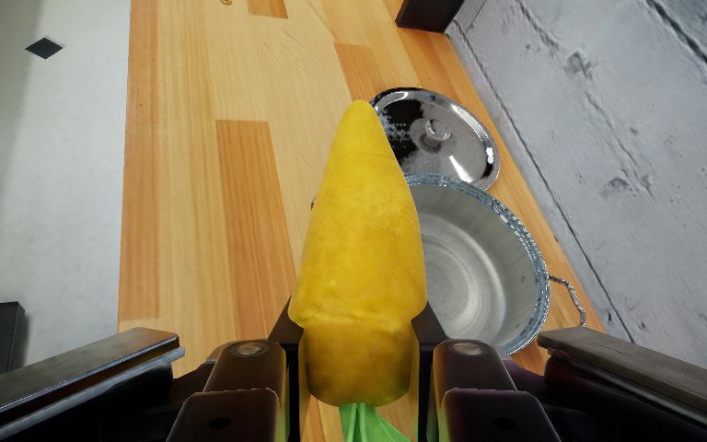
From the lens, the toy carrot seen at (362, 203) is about 5 inches away.
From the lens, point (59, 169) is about 33 inches away.
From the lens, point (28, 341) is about 26 inches away.
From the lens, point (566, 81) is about 11 inches away.
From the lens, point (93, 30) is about 42 inches away.
